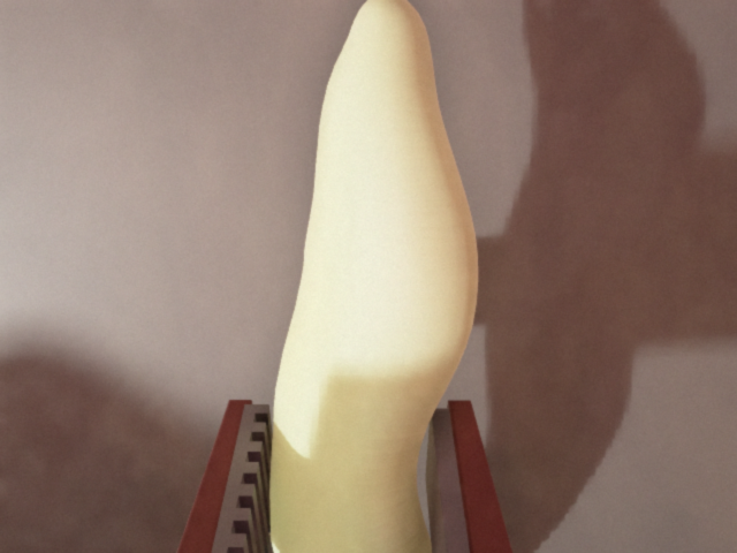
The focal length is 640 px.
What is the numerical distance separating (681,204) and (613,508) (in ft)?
0.268

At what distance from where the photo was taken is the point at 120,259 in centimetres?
13.9

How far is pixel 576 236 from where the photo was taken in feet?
0.489

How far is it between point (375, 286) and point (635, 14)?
0.095m

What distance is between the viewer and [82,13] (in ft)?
0.412

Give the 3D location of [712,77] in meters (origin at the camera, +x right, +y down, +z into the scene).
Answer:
(0.077, -0.044, 0.143)

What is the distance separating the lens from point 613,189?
0.147m

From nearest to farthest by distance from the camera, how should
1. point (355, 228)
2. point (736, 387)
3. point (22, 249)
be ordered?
point (355, 228)
point (22, 249)
point (736, 387)

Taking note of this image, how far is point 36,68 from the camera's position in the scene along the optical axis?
0.127 meters

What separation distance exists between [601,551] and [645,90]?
0.395ft

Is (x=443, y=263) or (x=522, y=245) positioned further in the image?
(x=522, y=245)

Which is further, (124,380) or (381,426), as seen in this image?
(124,380)

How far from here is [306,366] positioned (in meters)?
0.093

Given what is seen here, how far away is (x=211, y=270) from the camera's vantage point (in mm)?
142

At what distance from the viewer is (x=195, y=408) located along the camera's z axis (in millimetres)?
150

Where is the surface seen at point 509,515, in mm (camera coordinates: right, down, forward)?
(37, 63, 168)

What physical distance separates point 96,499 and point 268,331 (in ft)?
0.195
